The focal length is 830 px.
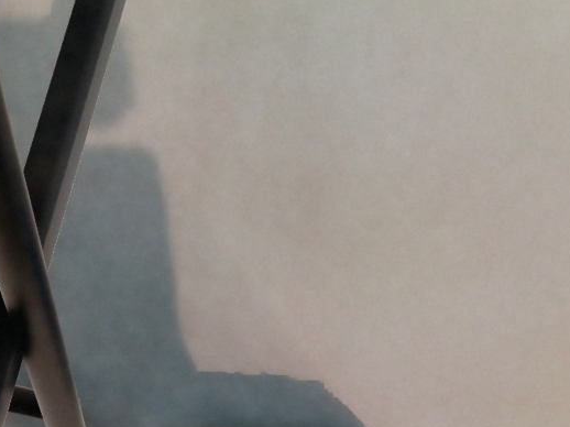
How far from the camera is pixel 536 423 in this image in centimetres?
25.5

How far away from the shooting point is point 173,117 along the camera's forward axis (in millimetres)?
279

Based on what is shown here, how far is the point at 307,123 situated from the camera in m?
0.278

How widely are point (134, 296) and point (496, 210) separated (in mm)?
121

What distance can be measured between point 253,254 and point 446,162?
0.232ft

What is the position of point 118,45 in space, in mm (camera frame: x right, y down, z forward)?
(-57, -57, 286)

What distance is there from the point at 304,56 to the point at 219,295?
8.6 centimetres

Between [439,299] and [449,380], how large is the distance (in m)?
0.025

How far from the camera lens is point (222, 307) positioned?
26.4 cm

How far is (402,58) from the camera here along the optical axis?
0.284 metres

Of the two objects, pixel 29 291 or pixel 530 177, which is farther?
pixel 530 177

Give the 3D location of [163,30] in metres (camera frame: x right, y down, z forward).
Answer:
(-0.042, -0.063, 0.287)

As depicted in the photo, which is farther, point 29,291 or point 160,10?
point 160,10

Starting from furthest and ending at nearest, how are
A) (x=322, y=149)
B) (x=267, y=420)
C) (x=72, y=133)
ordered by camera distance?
(x=322, y=149), (x=267, y=420), (x=72, y=133)

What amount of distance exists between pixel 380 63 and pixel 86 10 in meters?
0.117

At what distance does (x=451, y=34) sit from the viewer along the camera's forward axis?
0.285 meters

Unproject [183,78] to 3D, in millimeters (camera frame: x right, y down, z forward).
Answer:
(-34, -46, 283)

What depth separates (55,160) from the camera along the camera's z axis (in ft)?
0.614

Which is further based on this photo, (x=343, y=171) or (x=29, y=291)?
(x=343, y=171)

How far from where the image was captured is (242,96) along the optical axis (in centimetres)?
28.1

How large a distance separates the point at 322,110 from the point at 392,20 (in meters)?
0.041

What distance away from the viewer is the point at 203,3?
289 millimetres

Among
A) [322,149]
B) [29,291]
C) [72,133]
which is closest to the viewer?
[29,291]
